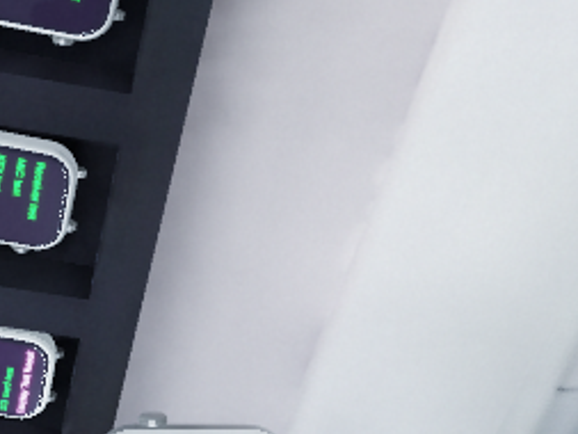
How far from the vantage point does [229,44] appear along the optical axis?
0.916 feet

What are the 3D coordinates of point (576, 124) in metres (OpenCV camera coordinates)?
(0.091, -0.030, 0.306)

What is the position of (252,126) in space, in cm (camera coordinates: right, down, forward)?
(-1.2, -2.9, 29.3)

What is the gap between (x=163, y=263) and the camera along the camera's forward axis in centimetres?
31.2

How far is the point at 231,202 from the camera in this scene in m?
0.304

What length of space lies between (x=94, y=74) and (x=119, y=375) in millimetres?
102

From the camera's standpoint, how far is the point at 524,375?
353 millimetres

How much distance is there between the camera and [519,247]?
12.81 inches

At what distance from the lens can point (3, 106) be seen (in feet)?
0.825

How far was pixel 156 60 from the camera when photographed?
0.253m

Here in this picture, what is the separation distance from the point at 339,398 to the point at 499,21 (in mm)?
149

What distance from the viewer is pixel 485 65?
0.293m

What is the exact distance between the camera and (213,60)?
281mm

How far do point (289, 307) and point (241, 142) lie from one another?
66mm

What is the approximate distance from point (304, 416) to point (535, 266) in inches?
3.96

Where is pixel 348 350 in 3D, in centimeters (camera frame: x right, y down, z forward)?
(2.1, 4.9, 33.8)
